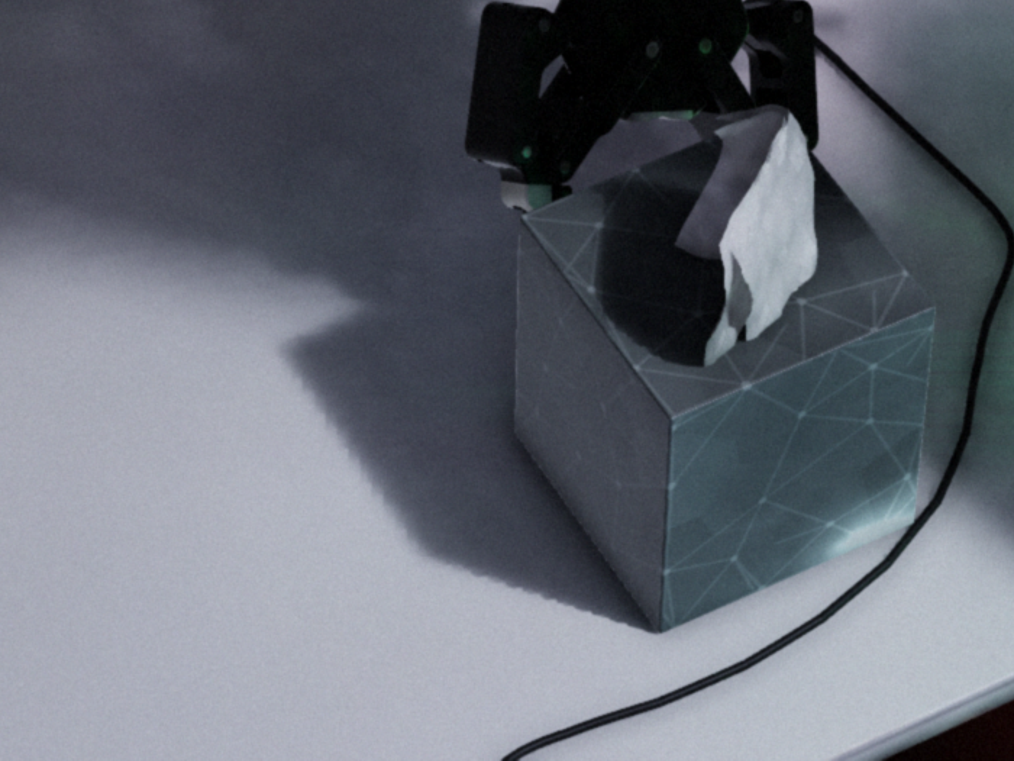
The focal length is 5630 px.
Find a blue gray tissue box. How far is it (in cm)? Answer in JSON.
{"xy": [791, 429], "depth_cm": 201.3}
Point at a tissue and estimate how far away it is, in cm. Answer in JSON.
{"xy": [756, 244], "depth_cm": 196.1}
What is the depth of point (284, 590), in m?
2.08
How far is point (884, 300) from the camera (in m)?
2.01
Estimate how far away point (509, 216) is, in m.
2.20
